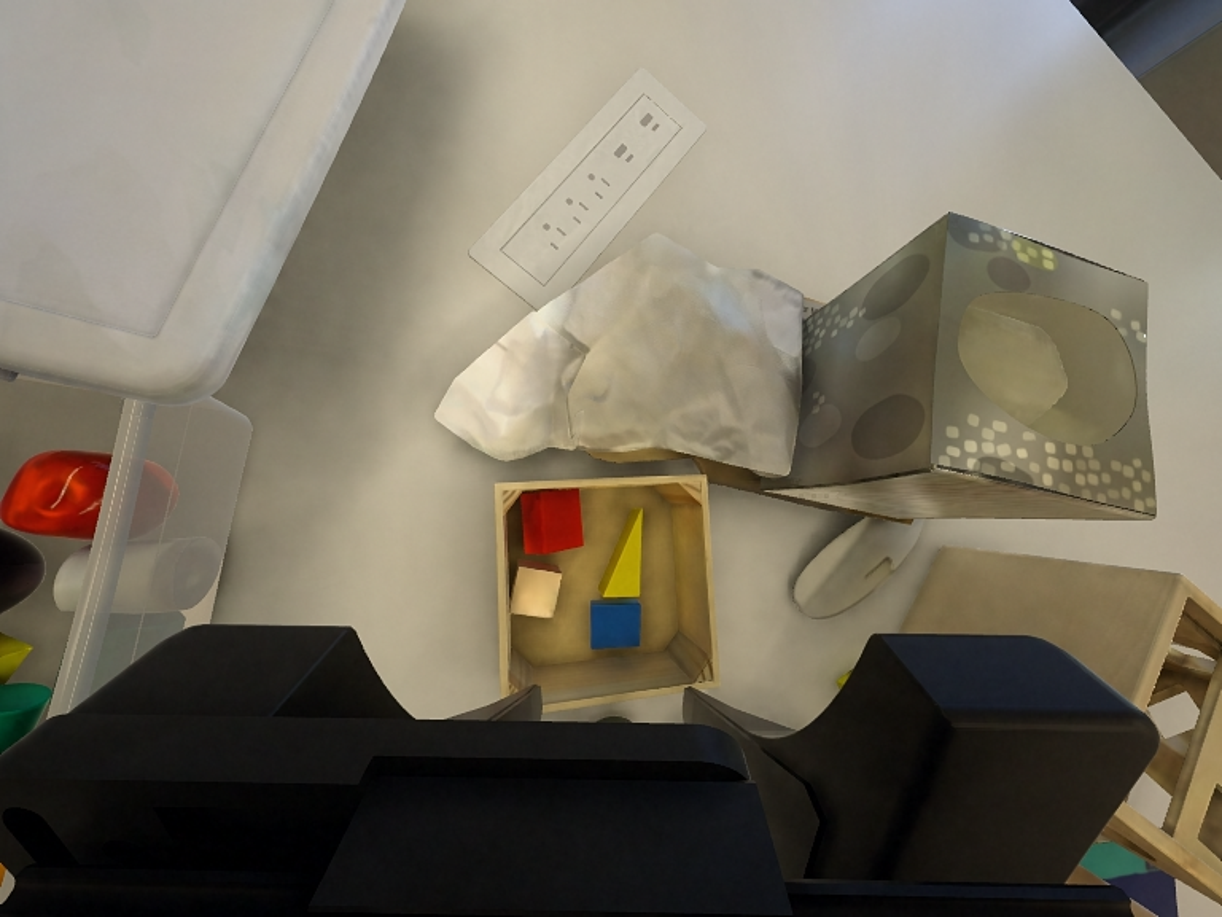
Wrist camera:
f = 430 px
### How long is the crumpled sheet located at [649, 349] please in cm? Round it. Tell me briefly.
Approximately 19 cm.

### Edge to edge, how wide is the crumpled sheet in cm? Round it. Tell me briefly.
Somewhere near 14 cm.

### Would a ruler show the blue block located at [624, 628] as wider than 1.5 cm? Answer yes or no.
yes

